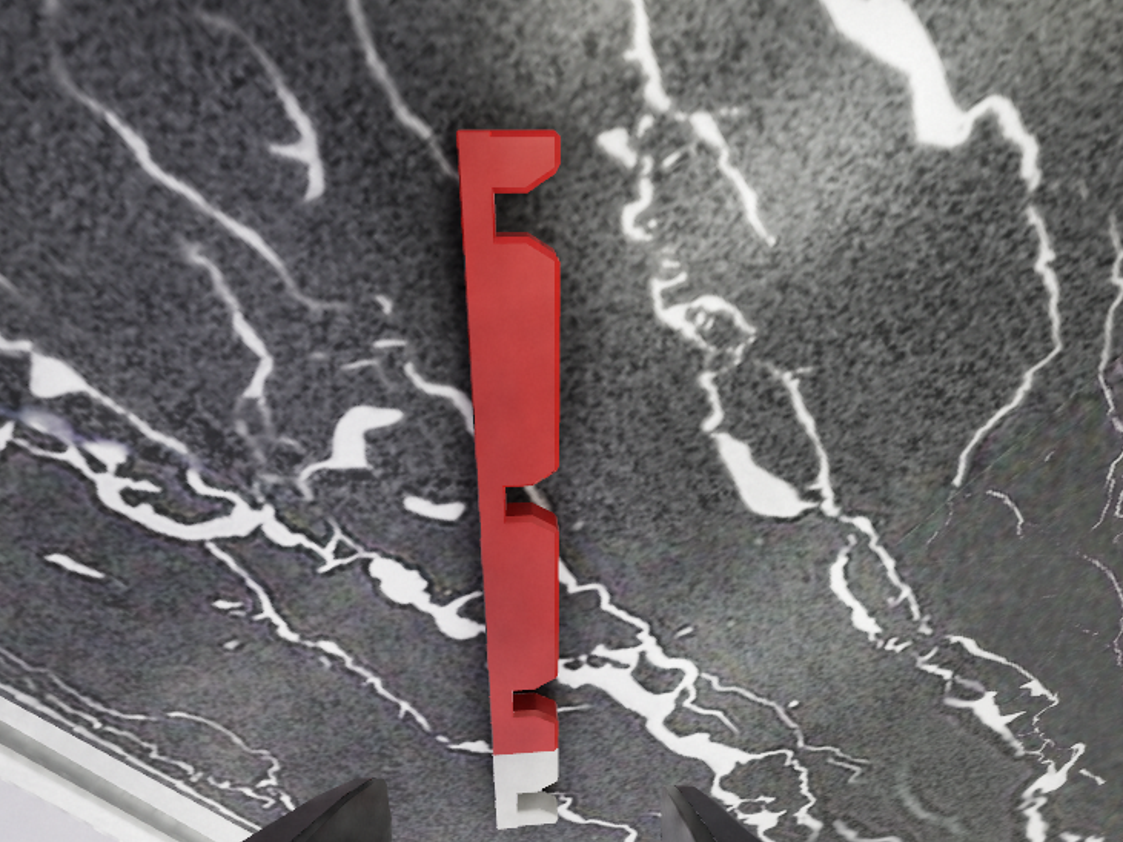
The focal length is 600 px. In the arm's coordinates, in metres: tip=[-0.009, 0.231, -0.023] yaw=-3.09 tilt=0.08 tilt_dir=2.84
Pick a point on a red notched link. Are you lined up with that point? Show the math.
Red notched link: pixel (529, 386)
Going straight down, the gripper lands at: (511, 590)
Offset right in the image ≈ 0.004 m
Offset up in the image ≈ 0.044 m
Image right, in the arm's axes = (cos(yaw), sin(yaw)) = (cos(-3.09), sin(-3.09)) = (-0.999, -0.052)
Image up, in the arm's axes = (-sin(yaw), cos(yaw)) = (0.052, -0.999)
Move = offset right × image right + offset up × image up = 0.004 × (-0.999, -0.052) + 0.044 × (0.052, -0.999) = (-0.002, -0.044) m
Goal = tip + move = (-0.009, 0.231) + (-0.002, -0.044) = (-0.011, 0.187) m
Length of the move = √((-0.002)² + (-0.044)²) = 0.044 m
Lined up (within 0.02 m)? 0.044 ≥ 0.02, so no
